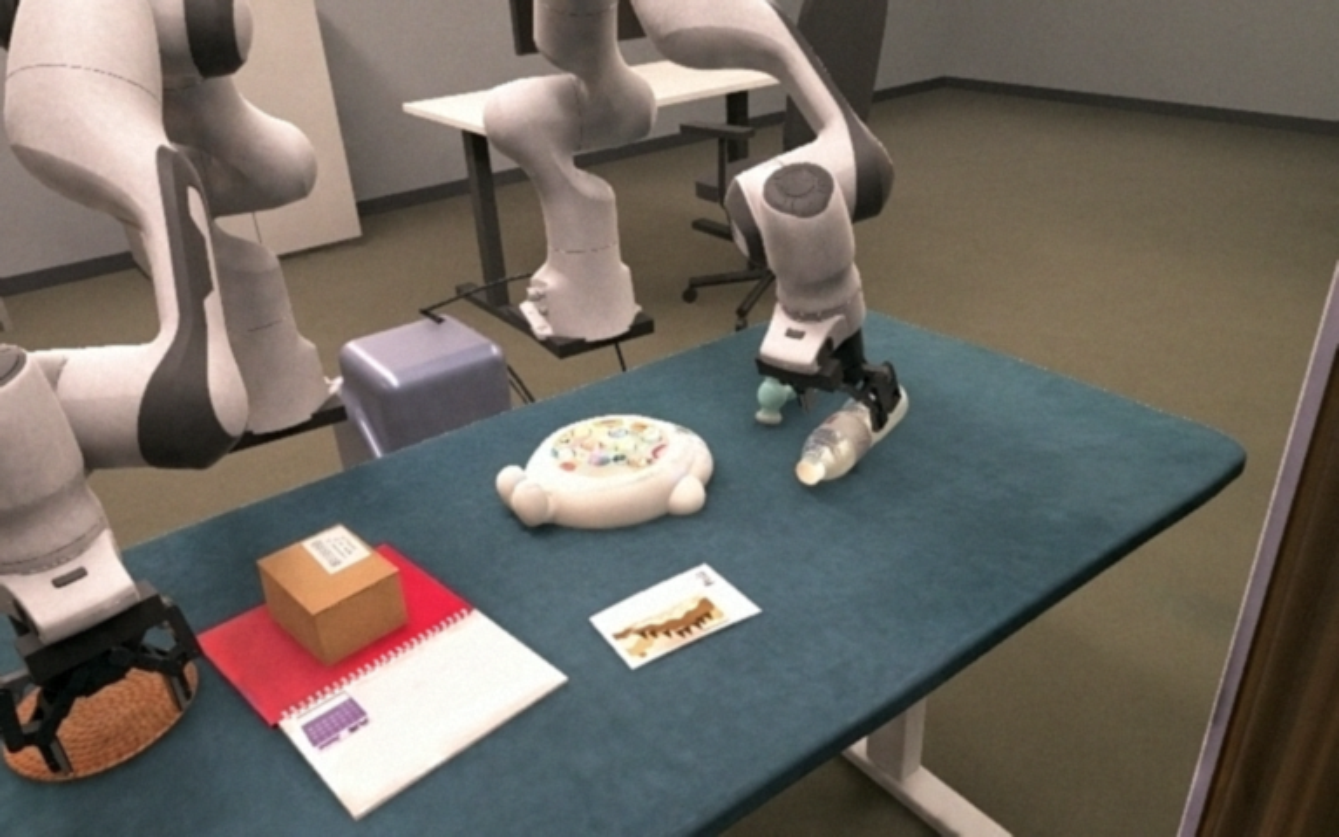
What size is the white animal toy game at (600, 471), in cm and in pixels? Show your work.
Real span ≈ 24.4 cm
Edges: (500, 471), (710, 471)
Span in pixels = 710 - 500 = 210 px
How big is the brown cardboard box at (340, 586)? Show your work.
Real span ≈ 12.7 cm
Edges: (277, 622), (386, 561)
Span in pixels = √((386 - 277)² + (622 - 561)²) = 125 px
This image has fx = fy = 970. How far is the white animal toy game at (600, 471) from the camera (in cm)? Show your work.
Distance from the camera = focal length × real span / span in pixels = 970 × 24.4 / 210 = 112.7 cm
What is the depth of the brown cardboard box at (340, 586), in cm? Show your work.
Distance from the camera = focal length × real span / span in pixels = 970 × 12.7 / 125 = 98.6 cm
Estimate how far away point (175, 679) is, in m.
0.815
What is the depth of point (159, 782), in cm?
80.0
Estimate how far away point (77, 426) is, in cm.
71.9
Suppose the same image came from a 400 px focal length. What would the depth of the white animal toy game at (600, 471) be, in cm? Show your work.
Distance from the camera = focal length × real span / span in pixels = 400 × 24.4 / 210 = 46.5 cm
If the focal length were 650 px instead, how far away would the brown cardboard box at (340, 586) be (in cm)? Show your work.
Distance from the camera = focal length × real span / span in pixels = 650 × 12.7 / 125 = 66.0 cm
